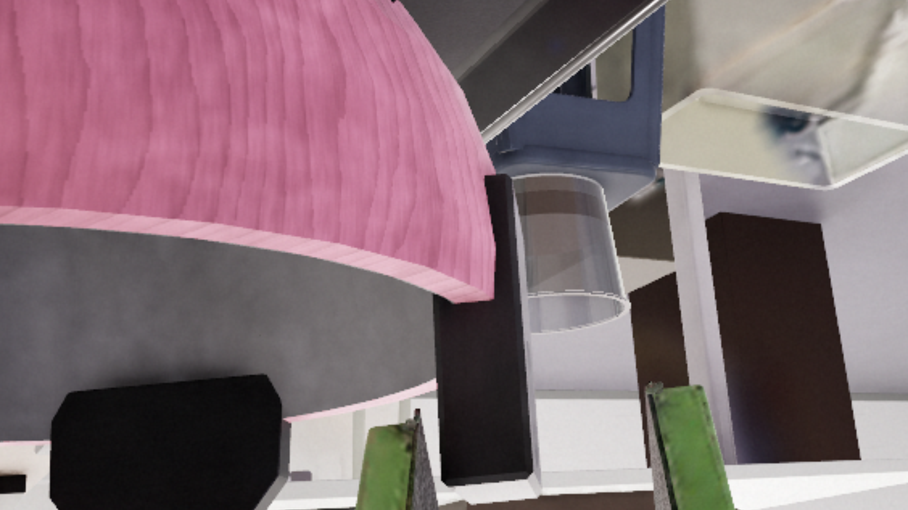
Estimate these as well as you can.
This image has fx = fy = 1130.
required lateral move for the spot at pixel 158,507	Left
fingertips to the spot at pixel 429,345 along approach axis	6.1 centimetres
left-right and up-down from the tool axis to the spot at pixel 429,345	Left: 2.0 centimetres; down: 1.6 centimetres
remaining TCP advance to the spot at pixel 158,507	6.8 centimetres
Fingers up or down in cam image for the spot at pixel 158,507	Down
